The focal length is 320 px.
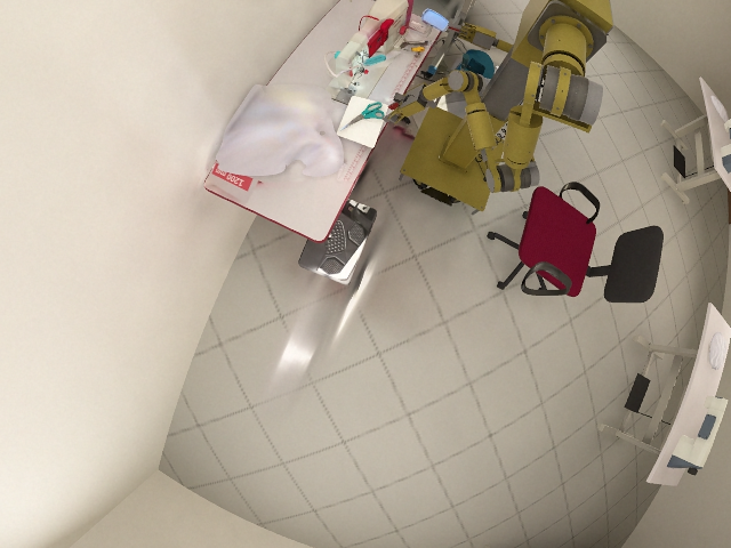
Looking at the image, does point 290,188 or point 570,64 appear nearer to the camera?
point 570,64

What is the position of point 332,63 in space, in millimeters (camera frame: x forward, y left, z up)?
(1145, 139, 902)

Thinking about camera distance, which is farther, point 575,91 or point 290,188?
point 290,188

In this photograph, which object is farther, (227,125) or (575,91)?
(227,125)

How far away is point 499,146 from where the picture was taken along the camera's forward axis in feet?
5.38

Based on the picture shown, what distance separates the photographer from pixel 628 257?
3.874ft

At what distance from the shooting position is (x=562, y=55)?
452mm

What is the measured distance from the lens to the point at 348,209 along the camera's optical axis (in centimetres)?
143.4

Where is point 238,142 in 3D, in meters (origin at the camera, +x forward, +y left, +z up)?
(1.074, 0.488, 0.505)

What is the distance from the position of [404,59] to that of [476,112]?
2.176 ft

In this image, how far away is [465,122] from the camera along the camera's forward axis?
4.041ft

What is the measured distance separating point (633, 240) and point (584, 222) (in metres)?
0.33

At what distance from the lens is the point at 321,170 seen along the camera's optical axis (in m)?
1.10

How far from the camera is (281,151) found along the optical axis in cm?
106.4

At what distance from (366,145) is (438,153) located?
657 mm

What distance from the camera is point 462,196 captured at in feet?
5.26

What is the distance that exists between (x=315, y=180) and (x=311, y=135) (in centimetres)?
17.6
